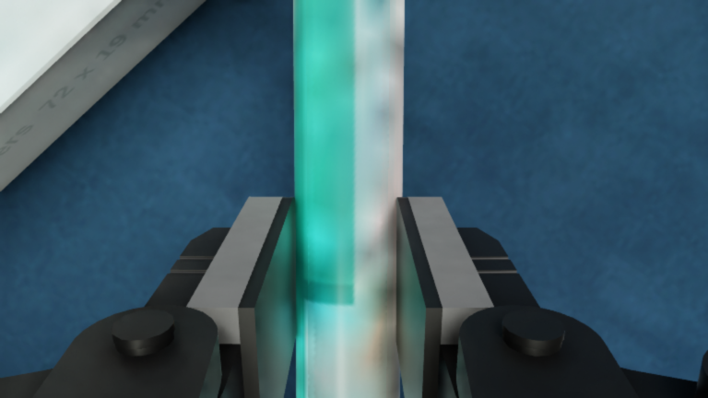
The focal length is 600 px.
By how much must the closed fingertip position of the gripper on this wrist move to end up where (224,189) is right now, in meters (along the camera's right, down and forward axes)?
(-0.033, -0.014, 0.071)

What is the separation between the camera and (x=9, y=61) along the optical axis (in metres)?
0.117

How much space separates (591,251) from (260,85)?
0.099 metres

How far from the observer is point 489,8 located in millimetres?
155

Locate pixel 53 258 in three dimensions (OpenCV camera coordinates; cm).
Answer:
(-8.1, 1.6, 16.2)

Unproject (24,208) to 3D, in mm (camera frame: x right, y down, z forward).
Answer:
(-88, 3, 160)

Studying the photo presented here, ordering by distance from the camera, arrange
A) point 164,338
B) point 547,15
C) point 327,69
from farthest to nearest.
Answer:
point 547,15, point 327,69, point 164,338

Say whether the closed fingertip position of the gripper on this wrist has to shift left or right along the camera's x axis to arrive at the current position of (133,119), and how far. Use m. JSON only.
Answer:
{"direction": "left", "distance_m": 0.056}

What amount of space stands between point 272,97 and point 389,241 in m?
0.080

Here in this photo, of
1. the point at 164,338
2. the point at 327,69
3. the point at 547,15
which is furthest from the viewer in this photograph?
the point at 547,15

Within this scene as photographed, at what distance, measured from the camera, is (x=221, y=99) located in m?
0.157

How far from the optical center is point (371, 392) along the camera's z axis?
3.54 inches

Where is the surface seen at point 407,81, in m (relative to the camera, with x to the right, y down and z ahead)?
(0.014, -0.031, 0.157)

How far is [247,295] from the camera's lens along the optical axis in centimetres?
6.0

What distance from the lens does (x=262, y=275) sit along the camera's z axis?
0.064 meters

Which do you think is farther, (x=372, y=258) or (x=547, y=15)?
(x=547, y=15)

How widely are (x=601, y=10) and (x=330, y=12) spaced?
10.1 centimetres

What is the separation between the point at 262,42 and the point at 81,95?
0.046 meters

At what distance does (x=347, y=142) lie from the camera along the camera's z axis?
0.279 feet

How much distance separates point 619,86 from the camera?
15.7 cm

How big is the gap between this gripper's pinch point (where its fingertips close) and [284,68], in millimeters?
83

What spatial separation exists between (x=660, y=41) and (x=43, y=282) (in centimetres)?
17.5

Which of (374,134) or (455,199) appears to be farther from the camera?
(455,199)

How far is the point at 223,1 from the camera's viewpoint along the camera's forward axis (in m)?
0.154

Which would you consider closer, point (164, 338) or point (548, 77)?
point (164, 338)

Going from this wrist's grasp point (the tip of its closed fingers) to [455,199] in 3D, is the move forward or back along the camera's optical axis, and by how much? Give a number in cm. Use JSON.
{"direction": "forward", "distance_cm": 7.1}
